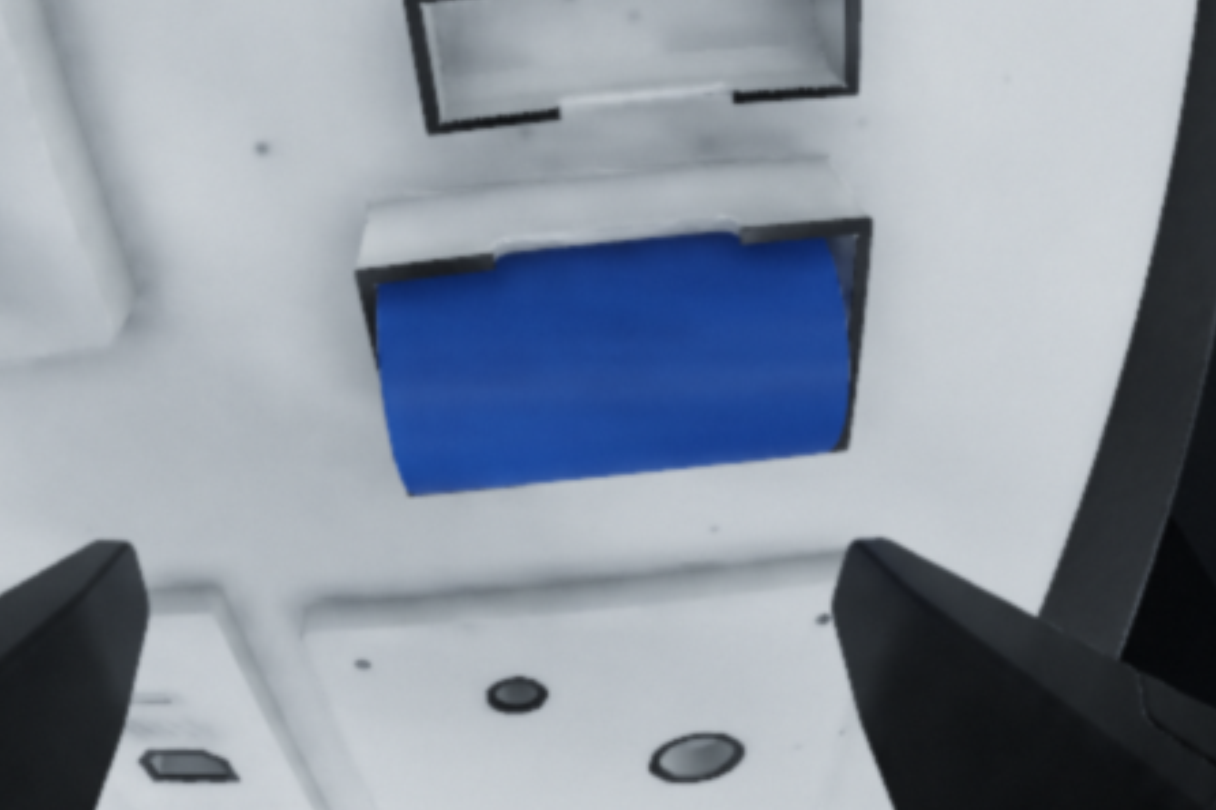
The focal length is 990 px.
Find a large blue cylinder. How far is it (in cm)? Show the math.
Position in the image: (737, 328)
Opposite edges: (379, 382), (847, 335)
Apparent size = √((847 − 379)² + (382 − 335)²) = 470 px
Physical size ≈ 5.8 cm
Depth = focal length × physical size ÷ apparent size = 990 × 5.8 ÷ 470 = 12.2 cm
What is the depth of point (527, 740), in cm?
20.5
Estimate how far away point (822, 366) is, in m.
0.12
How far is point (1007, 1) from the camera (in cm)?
11.6
